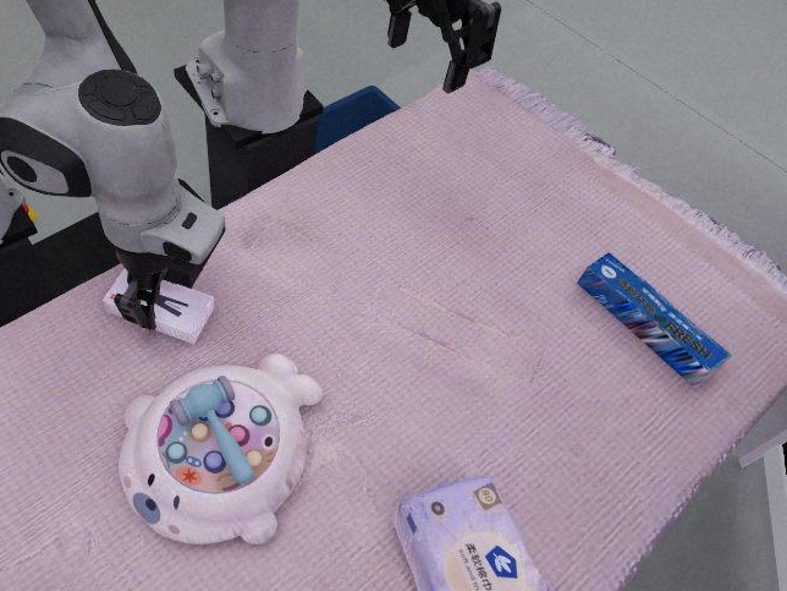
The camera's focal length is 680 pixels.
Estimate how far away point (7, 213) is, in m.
0.95
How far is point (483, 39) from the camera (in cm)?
65.9
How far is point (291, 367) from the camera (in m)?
0.84
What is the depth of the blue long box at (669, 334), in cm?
87.4
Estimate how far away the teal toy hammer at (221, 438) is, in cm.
75.5
